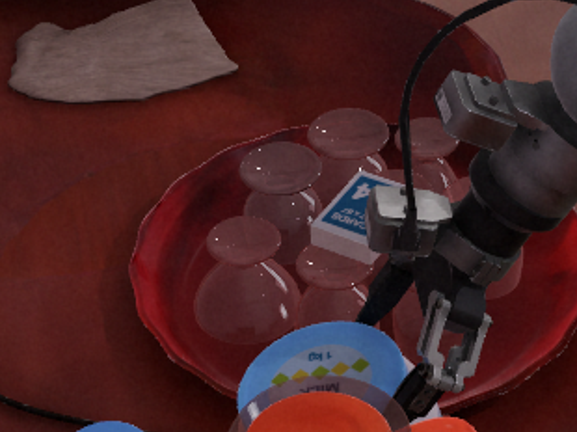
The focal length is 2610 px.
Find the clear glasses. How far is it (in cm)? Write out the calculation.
Pixel: (235, 298)
Edges: (238, 344), (263, 220)
Apparent span = √((263 - 238)² + (344 - 220)²) = 126 px
Physical span ≈ 9.9 cm
Distance from the camera = focal length · physical span / apparent span = 2610 · 9.9 / 126 = 205.1 cm
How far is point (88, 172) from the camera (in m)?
2.229
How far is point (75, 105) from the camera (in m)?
2.303
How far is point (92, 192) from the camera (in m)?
2.207
